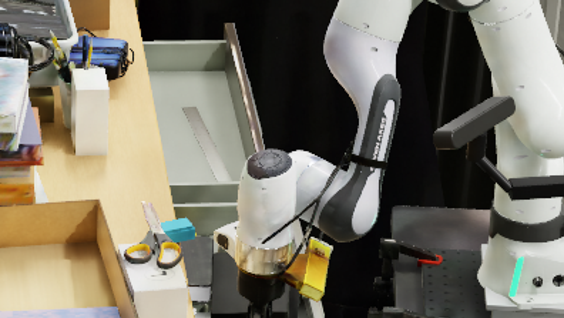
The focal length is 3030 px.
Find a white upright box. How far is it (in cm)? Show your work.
Position in the image: (91, 110)
Opposite edges: (89, 70), (89, 155)
Size in pixels = 155 - 70 = 85 px
Real size ≈ 14.0 cm
Distance from the camera = focal length × real size / size in pixels = 3030 × 14.0 / 85 = 499.1 cm
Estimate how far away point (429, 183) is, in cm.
616.5
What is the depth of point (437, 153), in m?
6.253
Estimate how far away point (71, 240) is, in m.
4.761
